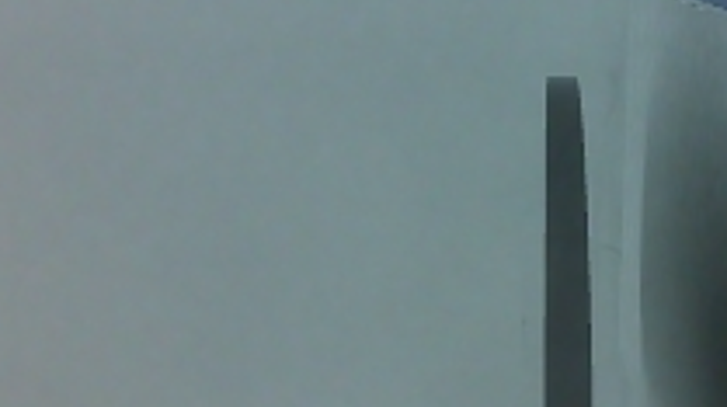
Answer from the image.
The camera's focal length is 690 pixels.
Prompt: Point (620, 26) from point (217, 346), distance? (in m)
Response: My estimate is 0.348 meters.

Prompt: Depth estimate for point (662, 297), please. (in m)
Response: Depth: 0.228 meters.

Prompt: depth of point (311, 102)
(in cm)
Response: Maybe 46.6 centimeters.

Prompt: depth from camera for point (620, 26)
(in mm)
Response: 411 millimeters.

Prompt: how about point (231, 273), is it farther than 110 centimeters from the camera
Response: No.

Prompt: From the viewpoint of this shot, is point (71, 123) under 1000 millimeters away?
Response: Yes.

